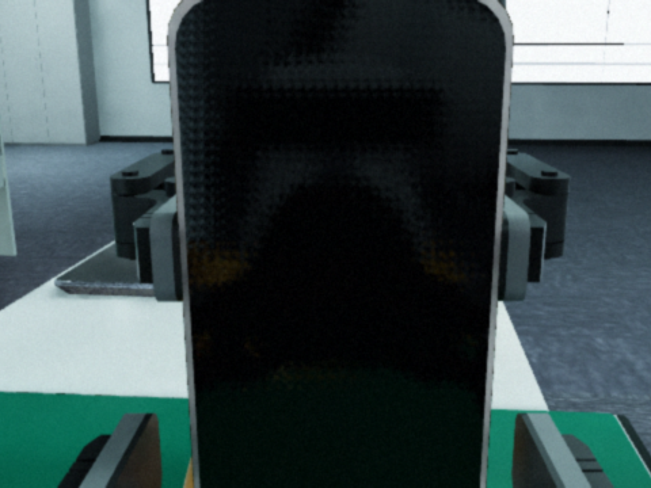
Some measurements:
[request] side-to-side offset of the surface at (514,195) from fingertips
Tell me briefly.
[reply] Maybe 2.0 inches to the right.
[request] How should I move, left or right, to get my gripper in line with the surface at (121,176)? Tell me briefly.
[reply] Pretty sure it's left.
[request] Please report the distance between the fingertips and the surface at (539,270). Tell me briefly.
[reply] About 2.5 inches from the surface at (539,270).
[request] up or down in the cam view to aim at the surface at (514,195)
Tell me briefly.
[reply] Move up in the image.
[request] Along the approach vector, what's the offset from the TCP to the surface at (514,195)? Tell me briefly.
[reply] The surface at (514,195) is 1.8 inches ahead.
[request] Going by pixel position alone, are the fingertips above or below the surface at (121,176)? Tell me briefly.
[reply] The fingertips appear below the surface at (121,176) in the image.
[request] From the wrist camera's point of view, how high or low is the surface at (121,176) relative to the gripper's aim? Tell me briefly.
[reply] Around 2.2 inches up, I think.
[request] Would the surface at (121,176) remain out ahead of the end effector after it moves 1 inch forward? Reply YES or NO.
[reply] YES.
